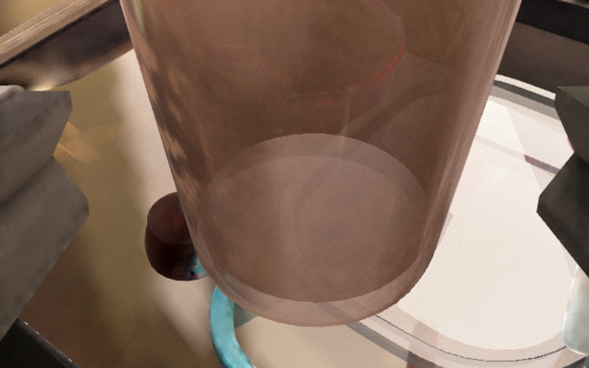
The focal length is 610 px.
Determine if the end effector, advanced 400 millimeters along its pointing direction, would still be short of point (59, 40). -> No
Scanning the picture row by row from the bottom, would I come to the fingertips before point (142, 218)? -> No
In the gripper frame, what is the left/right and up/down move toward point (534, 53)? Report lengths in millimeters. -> Right 134 millimeters / down 38 millimeters
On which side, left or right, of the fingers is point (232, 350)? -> Left
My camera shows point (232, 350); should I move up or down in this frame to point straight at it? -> Down
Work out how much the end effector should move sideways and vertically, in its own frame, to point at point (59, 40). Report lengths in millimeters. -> Left 125 millimeters / down 23 millimeters
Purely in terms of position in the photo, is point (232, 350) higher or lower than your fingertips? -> Lower
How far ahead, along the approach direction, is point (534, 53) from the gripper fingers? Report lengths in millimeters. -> Roughly 252 millimeters
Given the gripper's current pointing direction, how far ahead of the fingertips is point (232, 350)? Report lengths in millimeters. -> Roughly 82 millimeters
